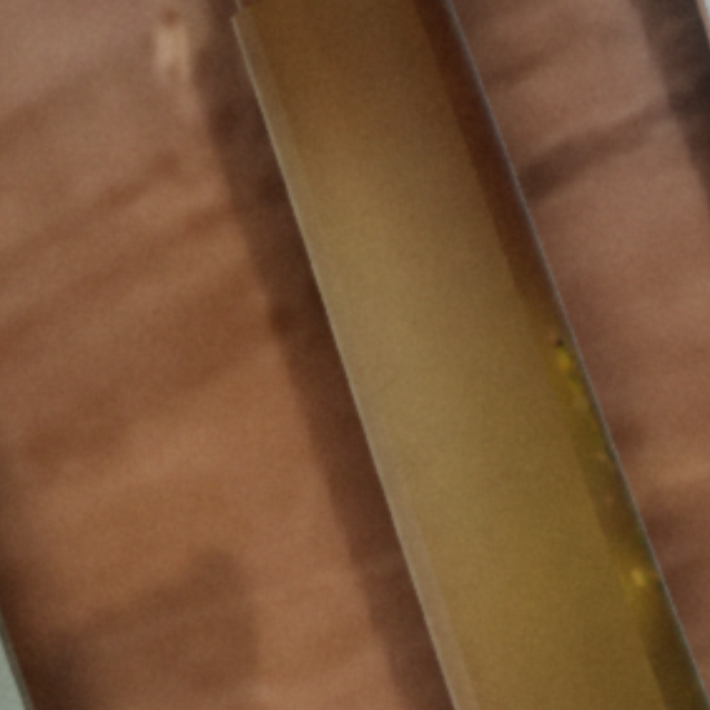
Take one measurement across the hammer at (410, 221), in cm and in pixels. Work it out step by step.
True size ≈ 2.6 cm
Endpoints: (308, 256), (519, 186)
Size in pixels = √((519 - 308)² + (256 - 186)²) = 222 px
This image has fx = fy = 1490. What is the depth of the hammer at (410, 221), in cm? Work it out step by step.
Distance = focal length · true size / size in pixels = 1490 · 2.6 / 222 = 17.5 cm
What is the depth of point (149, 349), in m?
0.20
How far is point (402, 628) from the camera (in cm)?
20.0
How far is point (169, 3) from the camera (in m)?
0.20
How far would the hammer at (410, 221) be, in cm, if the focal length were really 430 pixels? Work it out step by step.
Distance = focal length · true size / size in pixels = 430 · 2.6 / 222 = 5.0 cm
